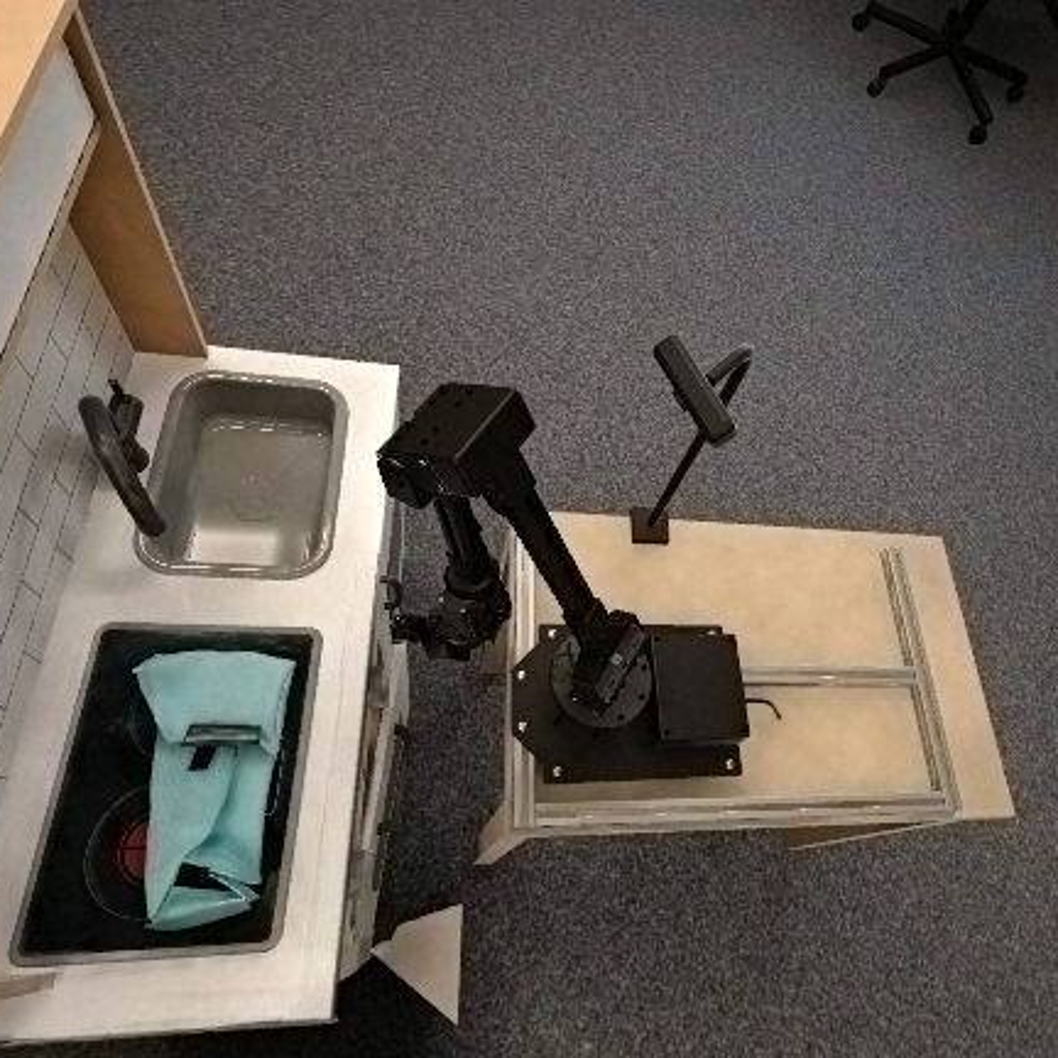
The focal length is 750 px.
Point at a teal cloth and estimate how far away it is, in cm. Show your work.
Location: (209, 696)
Edge pixels: (213, 651), (226, 915)
Size in the image = √((226 - 213)² + (915 - 651)²) = 264 px
True size ≈ 21.8 cm
Depth = focal length · true size / size in the image = 750 · 21.8 / 264 = 61.9 cm
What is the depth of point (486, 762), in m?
1.228
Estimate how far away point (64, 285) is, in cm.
66.9
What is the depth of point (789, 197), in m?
2.085
